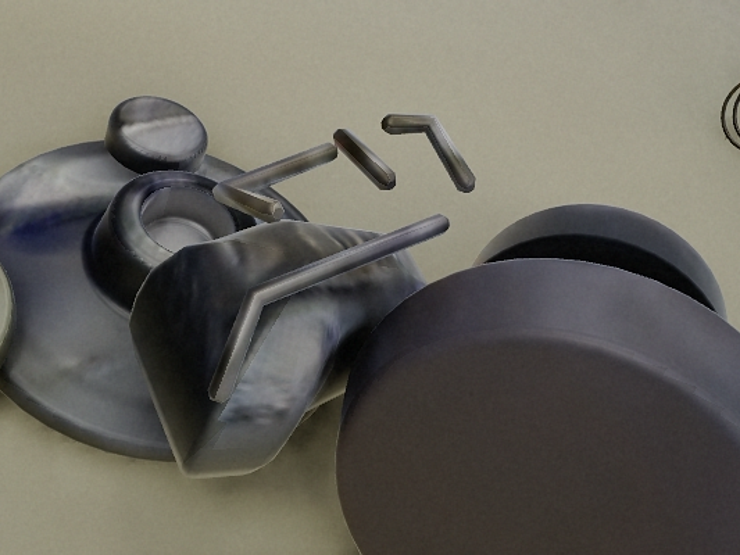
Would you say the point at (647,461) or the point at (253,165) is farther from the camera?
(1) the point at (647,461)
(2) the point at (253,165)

2

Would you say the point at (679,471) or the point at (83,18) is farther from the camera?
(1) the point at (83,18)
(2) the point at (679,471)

1

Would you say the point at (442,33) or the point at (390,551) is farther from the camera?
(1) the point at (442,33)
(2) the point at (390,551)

1

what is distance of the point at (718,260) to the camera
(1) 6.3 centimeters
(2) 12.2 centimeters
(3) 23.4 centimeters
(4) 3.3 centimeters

3

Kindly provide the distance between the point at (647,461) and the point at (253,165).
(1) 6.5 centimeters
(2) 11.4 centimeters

2

